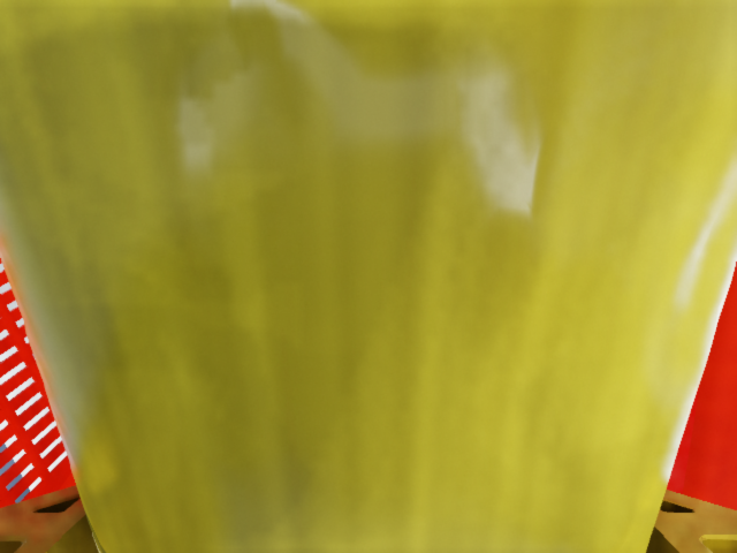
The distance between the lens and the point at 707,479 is 4.8 inches.
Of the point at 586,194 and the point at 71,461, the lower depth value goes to the point at 586,194.
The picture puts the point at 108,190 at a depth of 1.6 inches.
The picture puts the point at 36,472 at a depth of 8.0 inches.
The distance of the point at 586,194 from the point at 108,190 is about 1.4 inches.
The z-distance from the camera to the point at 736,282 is 3.9 inches.
